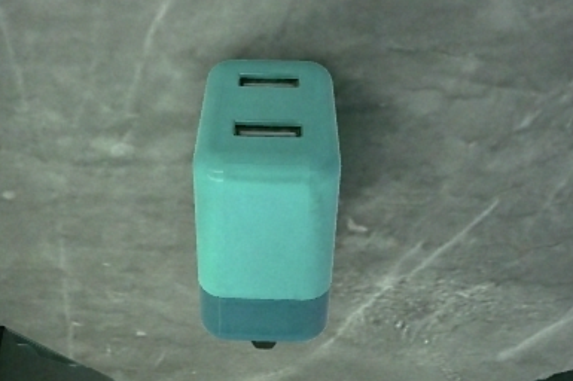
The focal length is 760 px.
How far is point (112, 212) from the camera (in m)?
0.191
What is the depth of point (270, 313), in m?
0.150
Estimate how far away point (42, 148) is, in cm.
18.1
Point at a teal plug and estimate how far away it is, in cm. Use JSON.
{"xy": [283, 207], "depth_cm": 13.5}
